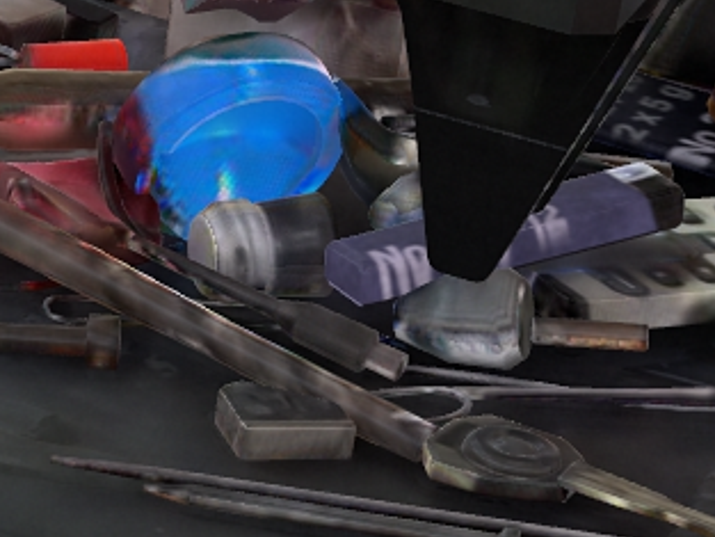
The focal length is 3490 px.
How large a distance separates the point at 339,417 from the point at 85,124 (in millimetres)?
107

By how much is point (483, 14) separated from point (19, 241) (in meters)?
0.127

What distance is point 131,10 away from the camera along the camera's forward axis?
0.842m

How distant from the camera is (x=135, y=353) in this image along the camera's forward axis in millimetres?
671

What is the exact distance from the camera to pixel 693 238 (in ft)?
2.387

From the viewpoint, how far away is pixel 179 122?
2.282ft

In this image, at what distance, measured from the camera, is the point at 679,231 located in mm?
730

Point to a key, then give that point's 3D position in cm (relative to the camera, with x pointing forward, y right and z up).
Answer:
(453, 453), at (63.8, 1.8, -3.4)

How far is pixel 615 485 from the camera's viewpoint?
2.075 feet

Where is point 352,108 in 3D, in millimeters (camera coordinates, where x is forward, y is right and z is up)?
(710, -1, 32)

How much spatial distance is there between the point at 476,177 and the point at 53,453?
0.092 metres

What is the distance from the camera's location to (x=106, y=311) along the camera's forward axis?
686 mm

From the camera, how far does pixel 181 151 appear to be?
2.305 feet

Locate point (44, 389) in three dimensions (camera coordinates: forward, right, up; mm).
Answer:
(651, -58, -23)
